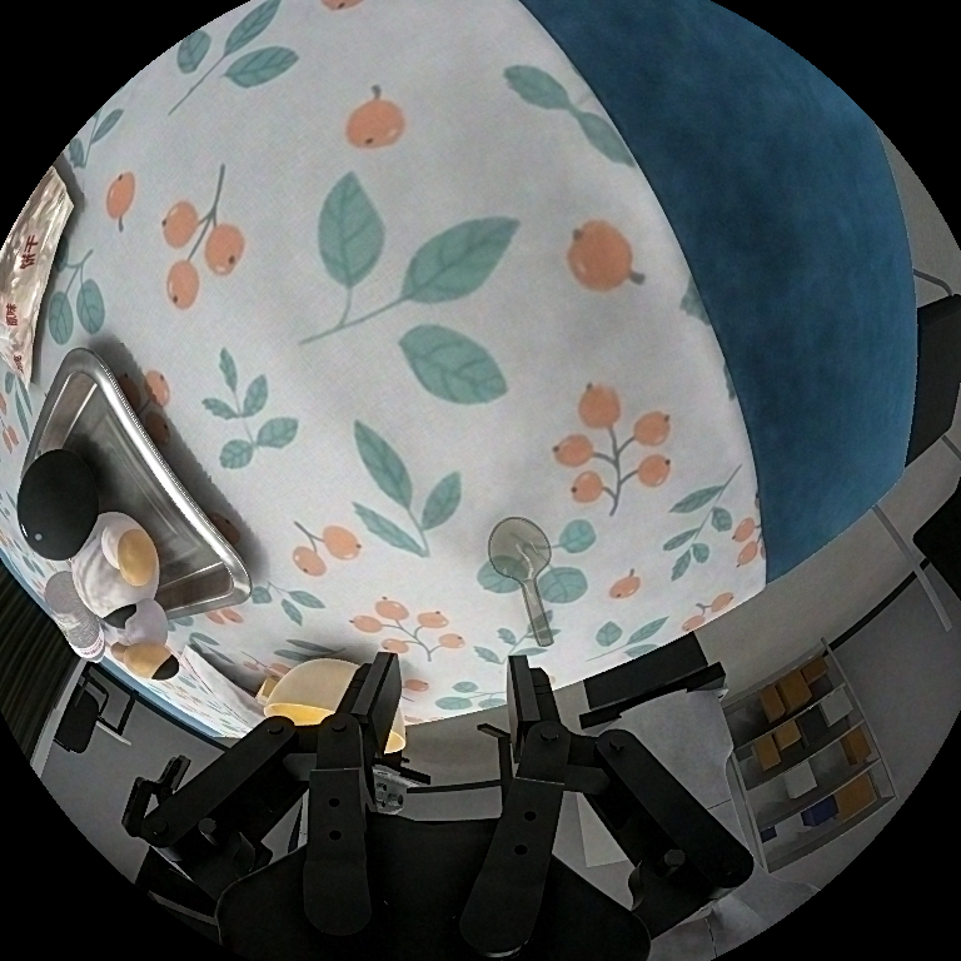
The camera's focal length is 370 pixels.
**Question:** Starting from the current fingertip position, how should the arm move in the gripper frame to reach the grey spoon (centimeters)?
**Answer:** right: 3.0, then up: 2.4, then forward: 7.4

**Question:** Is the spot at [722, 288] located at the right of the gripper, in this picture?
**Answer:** Yes

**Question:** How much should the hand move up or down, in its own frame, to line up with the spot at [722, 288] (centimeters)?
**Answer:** up: 15.7

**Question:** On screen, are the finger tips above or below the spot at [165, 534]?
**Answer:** Below

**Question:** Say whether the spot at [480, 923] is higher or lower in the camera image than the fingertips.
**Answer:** Lower

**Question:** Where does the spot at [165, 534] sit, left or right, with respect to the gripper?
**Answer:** left

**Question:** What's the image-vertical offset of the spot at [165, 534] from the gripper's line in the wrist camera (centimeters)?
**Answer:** up: 2.9

